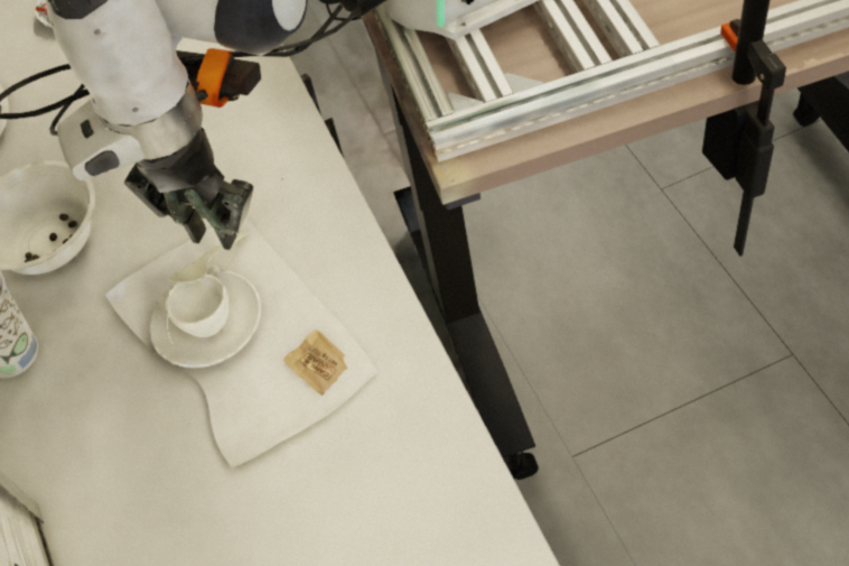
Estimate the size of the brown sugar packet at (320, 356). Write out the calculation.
Physical size ≈ 4.8 cm
Edges: (301, 378), (333, 344)
Size in pixels = sqrt((333 - 301)^2 + (378 - 344)^2) = 47 px
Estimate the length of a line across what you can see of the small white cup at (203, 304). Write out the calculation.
Physical size ≈ 6.2 cm
Edges: (171, 321), (227, 293)
Size in pixels = sqrt((227 - 171)^2 + (321 - 293)^2) = 63 px
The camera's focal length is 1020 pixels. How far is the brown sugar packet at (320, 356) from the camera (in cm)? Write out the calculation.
Depth = focal length * physical size / size in pixels = 1020 * 4.8 / 47 = 104.2 cm
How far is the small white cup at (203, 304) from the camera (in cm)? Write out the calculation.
Depth = focal length * physical size / size in pixels = 1020 * 6.2 / 63 = 100.4 cm
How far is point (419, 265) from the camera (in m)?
2.154
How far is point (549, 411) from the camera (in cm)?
190.7
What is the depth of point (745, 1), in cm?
113.0
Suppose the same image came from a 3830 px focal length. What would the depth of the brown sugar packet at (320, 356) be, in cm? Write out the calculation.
Depth = focal length * physical size / size in pixels = 3830 * 4.8 / 47 = 391.1 cm
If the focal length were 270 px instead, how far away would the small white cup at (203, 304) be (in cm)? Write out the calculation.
Depth = focal length * physical size / size in pixels = 270 * 6.2 / 63 = 26.6 cm
